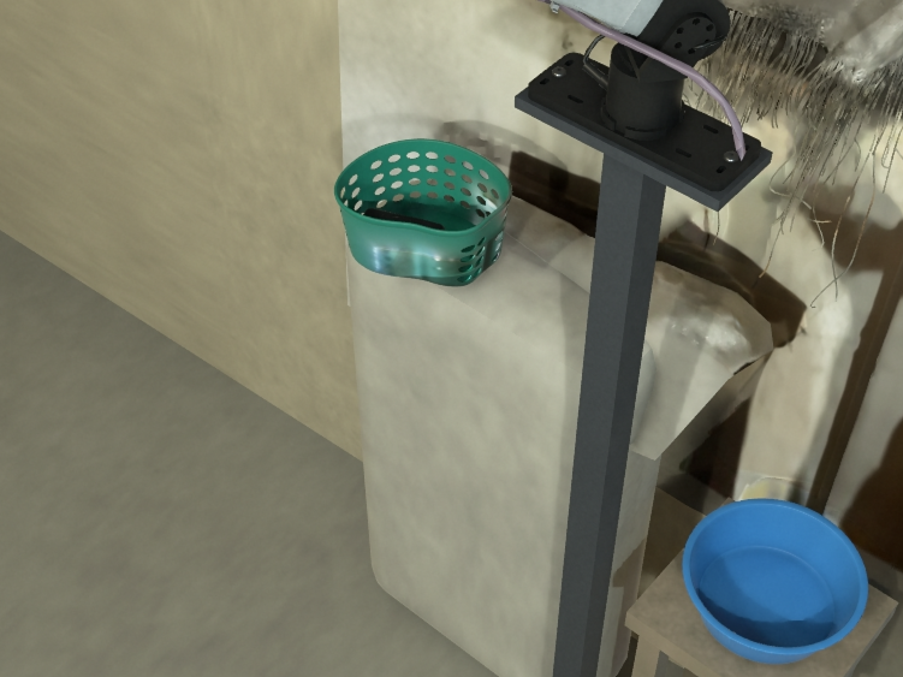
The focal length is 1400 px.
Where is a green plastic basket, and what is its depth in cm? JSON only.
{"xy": [394, 257], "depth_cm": 166.6}
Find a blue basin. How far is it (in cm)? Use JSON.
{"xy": [759, 565], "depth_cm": 177.7}
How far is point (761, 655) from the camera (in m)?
1.659
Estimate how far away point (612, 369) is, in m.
1.379
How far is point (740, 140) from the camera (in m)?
1.055
